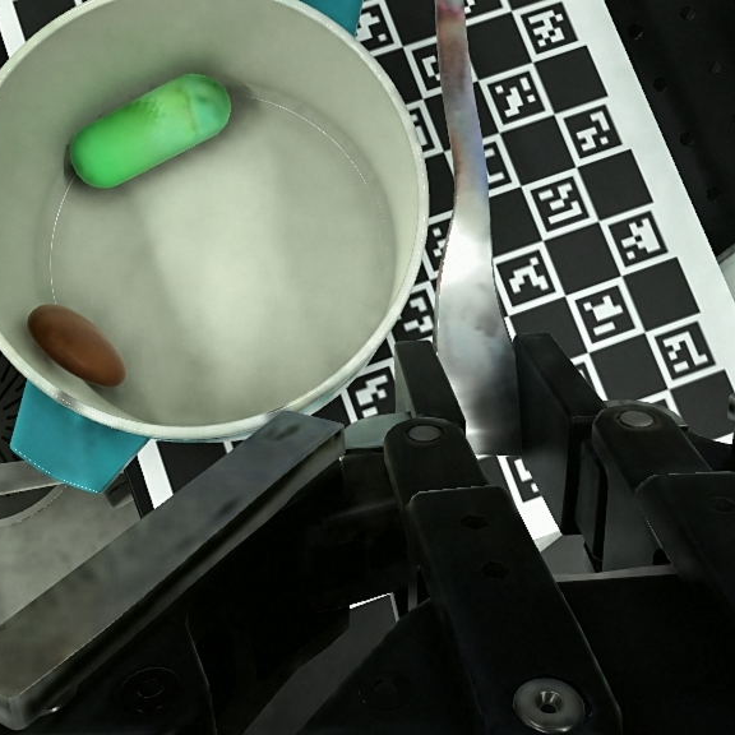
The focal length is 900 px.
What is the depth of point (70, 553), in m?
1.069
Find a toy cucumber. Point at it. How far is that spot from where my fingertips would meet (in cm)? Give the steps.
Where the fingertips would meet: pixel (473, 384), depth ≈ 17.5 cm
Toy cucumber: pixel (120, 155), depth ≈ 27.7 cm
Ahead = object depth - fingertip depth = 27.7 - 17.5 = 10.2 cm
Right of the fingertips ≈ -9.5 cm
Down from the fingertips ≈ -6.9 cm
Distance = √(ahead² + right² + down²) = √(10.2² + (-9.5)² + (-6.9)²) = 15.6 cm
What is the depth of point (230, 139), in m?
0.297
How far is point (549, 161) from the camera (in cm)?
30.4
